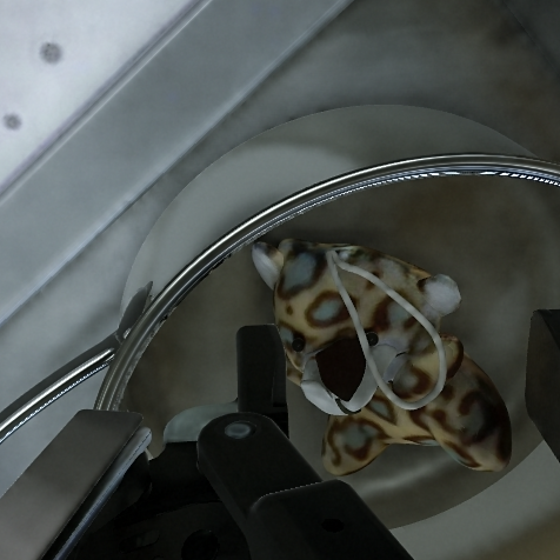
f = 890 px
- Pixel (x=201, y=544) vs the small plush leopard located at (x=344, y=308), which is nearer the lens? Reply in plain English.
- That would be pixel (x=201, y=544).
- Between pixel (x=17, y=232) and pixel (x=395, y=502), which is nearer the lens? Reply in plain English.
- Should be pixel (x=17, y=232).
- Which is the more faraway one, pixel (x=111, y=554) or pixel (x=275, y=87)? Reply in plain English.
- The farther one is pixel (x=275, y=87).
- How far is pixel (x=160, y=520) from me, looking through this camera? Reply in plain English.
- 117mm from the camera.
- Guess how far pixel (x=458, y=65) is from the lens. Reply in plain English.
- Approximately 200mm.
